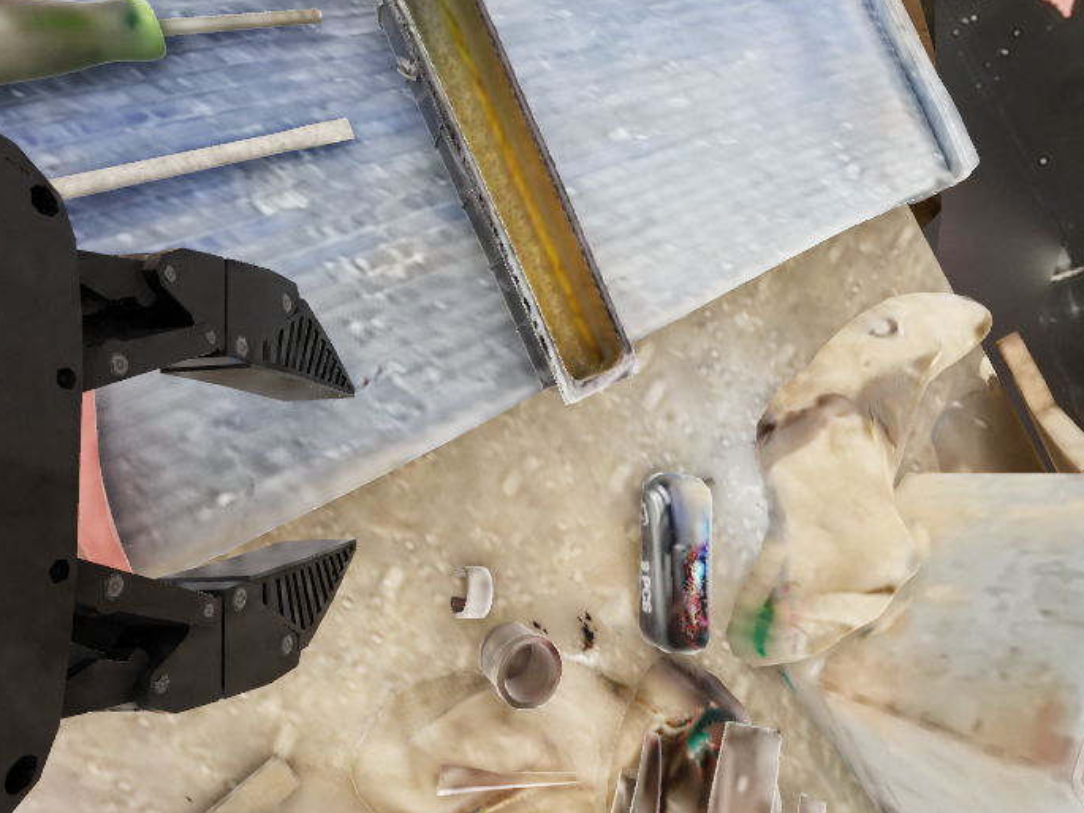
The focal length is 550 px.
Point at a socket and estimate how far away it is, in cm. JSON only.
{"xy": [524, 677], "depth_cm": 29.8}
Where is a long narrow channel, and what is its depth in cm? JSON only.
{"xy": [453, 89], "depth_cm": 27.2}
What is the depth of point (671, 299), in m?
0.314
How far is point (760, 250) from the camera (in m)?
0.345
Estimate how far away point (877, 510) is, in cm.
38.2
